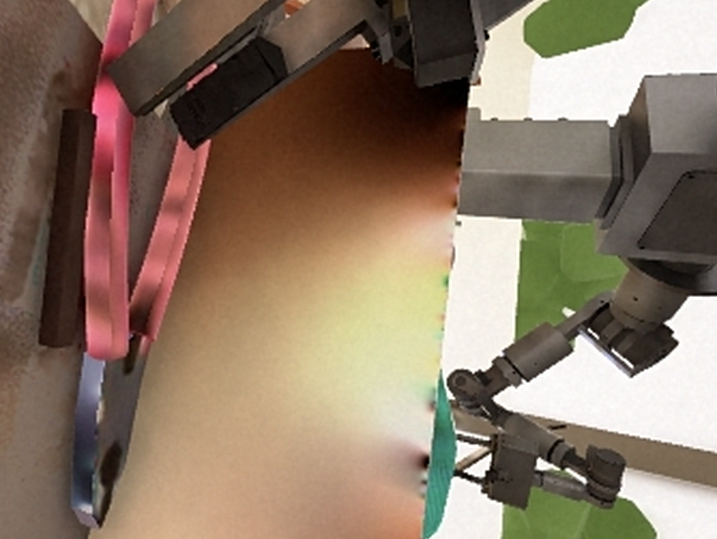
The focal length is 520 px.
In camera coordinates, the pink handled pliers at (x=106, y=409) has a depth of 184 millimetres.
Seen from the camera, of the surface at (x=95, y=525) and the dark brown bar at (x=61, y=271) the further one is the surface at (x=95, y=525).
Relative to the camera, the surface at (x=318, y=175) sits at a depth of 253 millimetres.
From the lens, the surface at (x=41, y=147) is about 148 millimetres away.
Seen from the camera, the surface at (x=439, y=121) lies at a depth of 257 millimetres.
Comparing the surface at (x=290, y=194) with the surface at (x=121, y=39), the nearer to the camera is the surface at (x=121, y=39).
